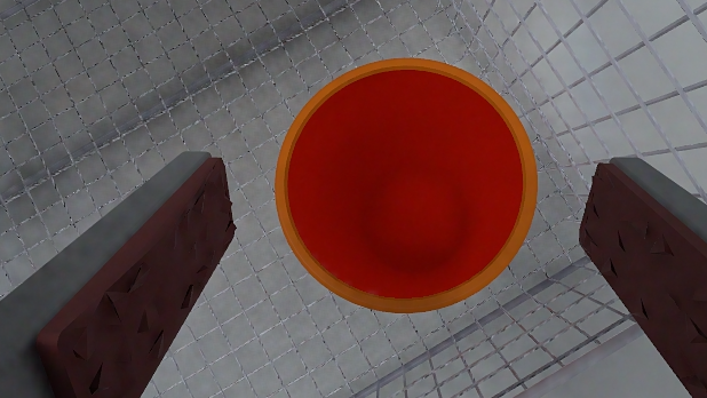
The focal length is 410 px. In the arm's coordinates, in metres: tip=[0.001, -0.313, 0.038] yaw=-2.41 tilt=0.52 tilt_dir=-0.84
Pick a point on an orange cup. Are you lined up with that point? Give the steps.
Orange cup: pixel (403, 135)
Spot straight below the gripper: (392, 198)
Gap right in the picture ≈ 0.003 m
Gap up in the picture ≈ 0.026 m
Picture right, in the arm's axes = (cos(yaw), sin(yaw)) = (cos(-2.41), sin(-2.41)) = (-0.744, -0.668)
Picture up, in the arm's axes = (-sin(yaw), cos(yaw)) = (0.668, -0.744)
Move = gap right × picture right + gap up × picture up = 0.003 × (-0.744, -0.668) + 0.026 × (0.668, -0.744) = (0.015, -0.021) m
Goal = tip + move = (0.001, -0.313) + (0.015, -0.021) = (0.016, -0.334) m
Distance to move = √(0.015² + (-0.021)²) = 0.026 m
Lined up (within 0.02 m)? 0.026 ≥ 0.02, so no
